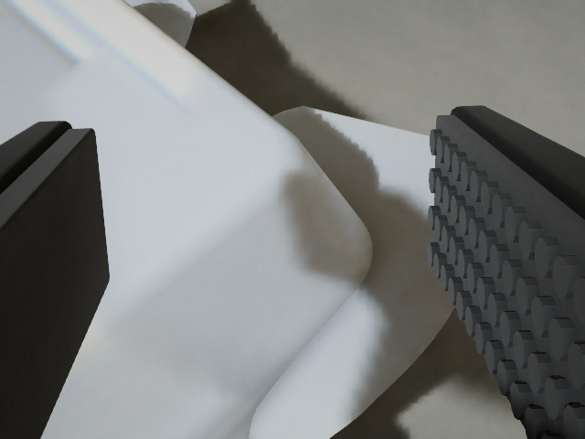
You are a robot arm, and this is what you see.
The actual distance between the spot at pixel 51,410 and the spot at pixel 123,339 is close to 77mm.
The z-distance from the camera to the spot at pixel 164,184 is 164mm.
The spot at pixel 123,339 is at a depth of 153mm.
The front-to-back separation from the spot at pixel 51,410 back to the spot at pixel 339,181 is 136mm.
